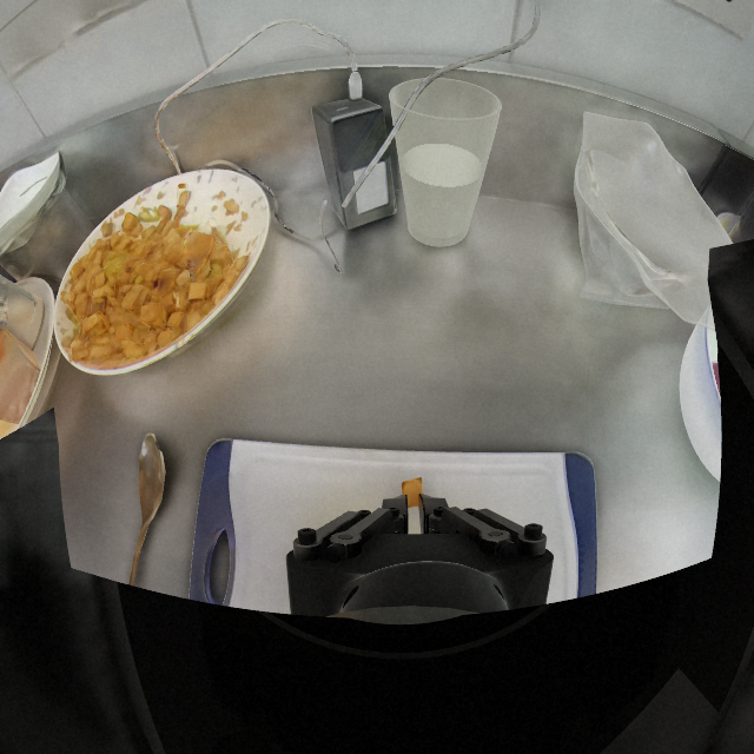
* **fingertip distance (the clear plastic bag at (670, 215)):** 33.3 cm
